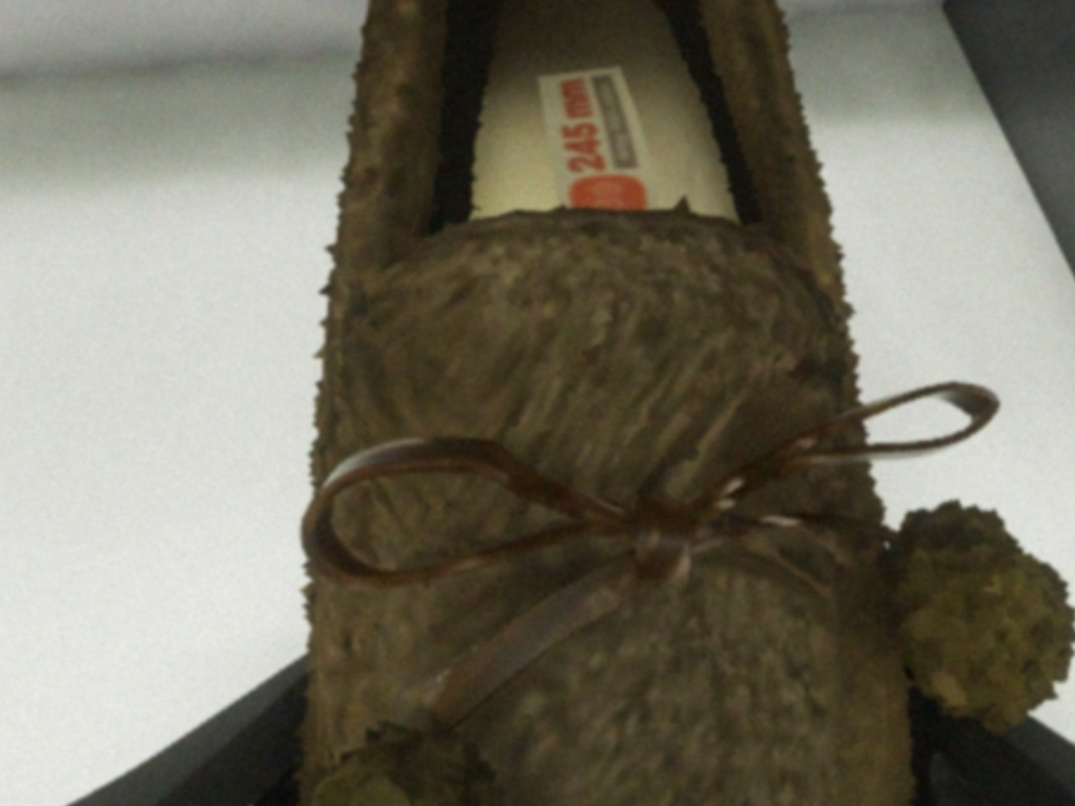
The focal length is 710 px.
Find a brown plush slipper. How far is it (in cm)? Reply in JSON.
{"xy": [663, 288], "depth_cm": 7.0}
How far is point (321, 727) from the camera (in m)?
0.087
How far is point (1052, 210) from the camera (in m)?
0.182
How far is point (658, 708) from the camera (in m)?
0.072
